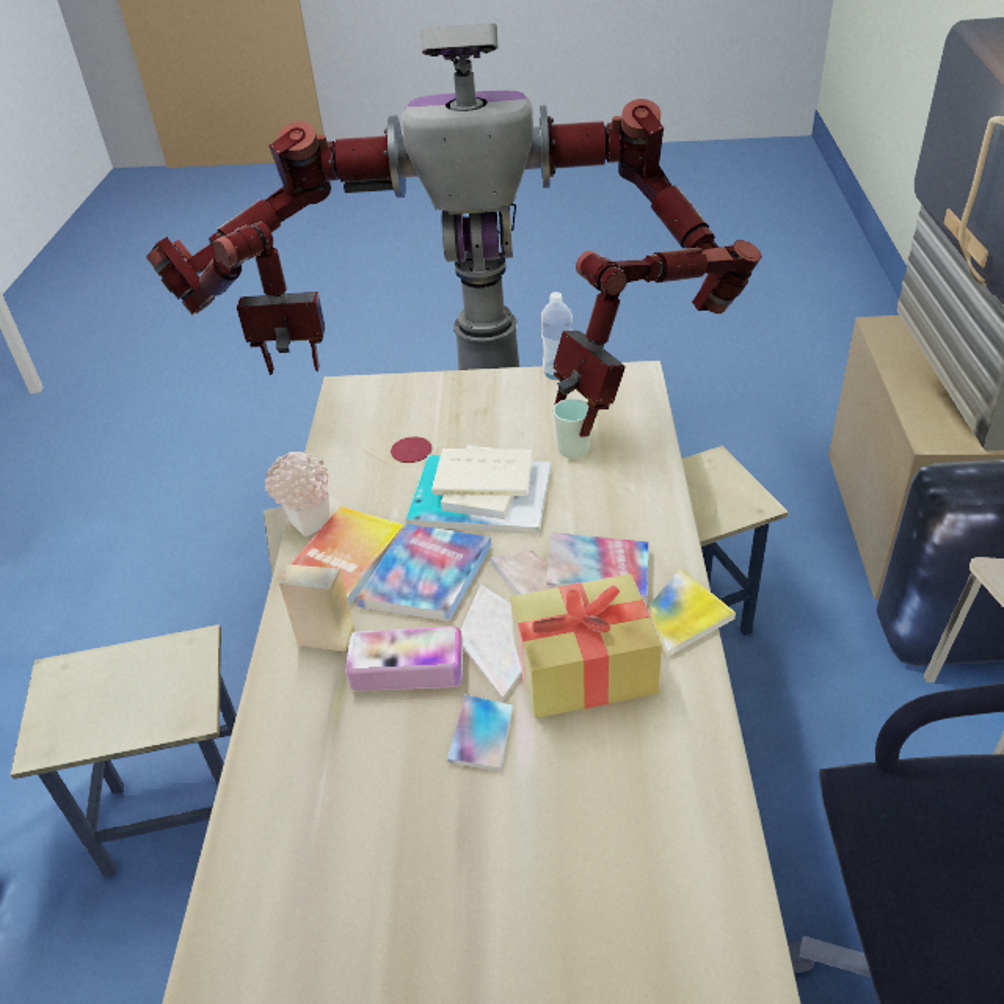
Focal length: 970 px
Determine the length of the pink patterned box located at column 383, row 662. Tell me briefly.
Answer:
19 centimetres, roughly.
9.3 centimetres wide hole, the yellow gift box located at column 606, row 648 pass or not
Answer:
no
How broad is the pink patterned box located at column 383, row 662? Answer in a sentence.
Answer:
That'd be about 10 centimetres.
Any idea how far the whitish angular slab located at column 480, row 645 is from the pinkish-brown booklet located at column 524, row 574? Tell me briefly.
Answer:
~17 centimetres
